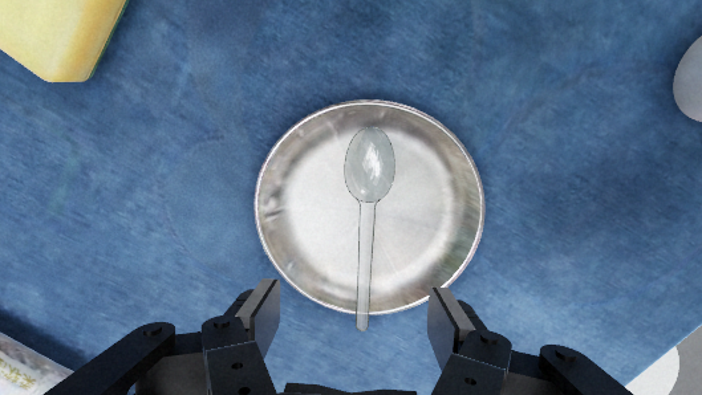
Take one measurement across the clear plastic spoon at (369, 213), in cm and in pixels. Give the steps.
Actual size ≈ 11.5 cm
Edge pixels: (369, 126), (369, 306)
Apparent size = 306 - 126 = 180 px
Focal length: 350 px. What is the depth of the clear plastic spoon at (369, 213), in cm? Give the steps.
Depth = focal length × actual size / apparent size = 350 × 11.5 / 180 = 22.4 cm
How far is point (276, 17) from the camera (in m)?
0.195
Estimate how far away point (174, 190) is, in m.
0.234
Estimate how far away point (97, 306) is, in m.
0.272
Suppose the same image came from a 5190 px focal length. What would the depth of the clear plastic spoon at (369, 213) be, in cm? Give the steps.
Depth = focal length × actual size / apparent size = 5190 × 11.5 / 180 = 331.6 cm
